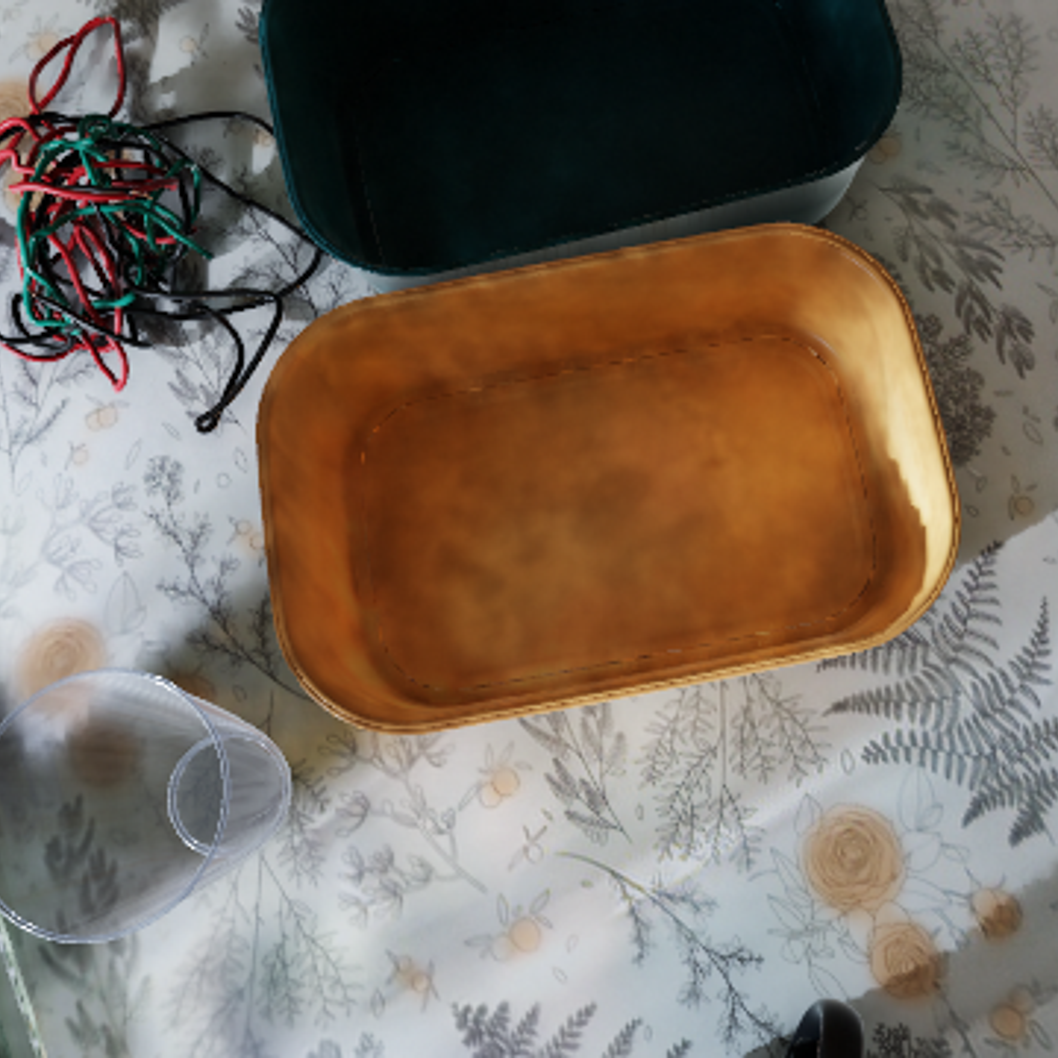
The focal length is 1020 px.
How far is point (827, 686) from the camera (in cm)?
41.2
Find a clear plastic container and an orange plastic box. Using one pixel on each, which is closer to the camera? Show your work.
Clear plastic container: pixel (121, 777), depth ≈ 38.3 cm
Orange plastic box: pixel (677, 483), depth ≈ 42.9 cm
Compare the depths: 38.3 < 42.9
Answer: clear plastic container
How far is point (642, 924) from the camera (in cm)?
39.3
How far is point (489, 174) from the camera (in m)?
0.462
